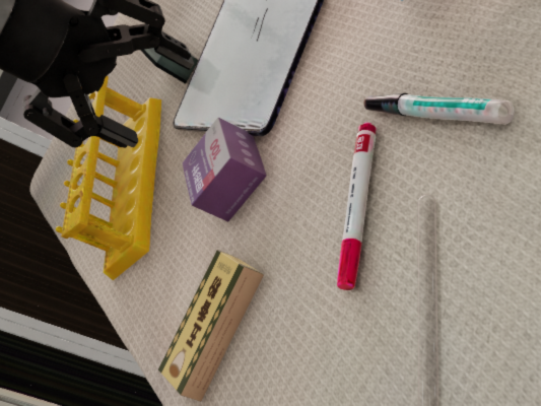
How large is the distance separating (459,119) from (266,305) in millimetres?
239

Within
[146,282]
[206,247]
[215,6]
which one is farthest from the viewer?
[215,6]

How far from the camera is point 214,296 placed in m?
0.806

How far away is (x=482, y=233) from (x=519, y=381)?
4.38 inches

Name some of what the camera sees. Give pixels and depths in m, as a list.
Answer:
- clear thin tube (427, 235): 0.629 m
- purple box (219, 151): 0.861 m
- yellow test tube rack (137, 199): 1.044 m

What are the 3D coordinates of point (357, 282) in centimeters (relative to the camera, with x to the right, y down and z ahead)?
(6.7, 6.1, 69.0)

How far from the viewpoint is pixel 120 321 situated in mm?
990

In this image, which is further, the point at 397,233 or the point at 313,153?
the point at 313,153

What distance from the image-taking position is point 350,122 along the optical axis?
30.85 inches

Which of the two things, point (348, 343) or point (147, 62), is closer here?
point (348, 343)

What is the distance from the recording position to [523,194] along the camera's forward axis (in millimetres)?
589

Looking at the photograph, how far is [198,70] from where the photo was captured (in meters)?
1.075

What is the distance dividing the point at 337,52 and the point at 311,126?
0.077 m

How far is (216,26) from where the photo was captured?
108.2cm

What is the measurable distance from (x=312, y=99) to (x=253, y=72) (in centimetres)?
12.8

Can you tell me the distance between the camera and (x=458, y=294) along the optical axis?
0.600 metres

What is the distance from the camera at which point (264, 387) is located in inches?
28.86

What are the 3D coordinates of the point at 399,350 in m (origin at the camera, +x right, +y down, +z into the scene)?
(0.090, 0.103, 0.624)
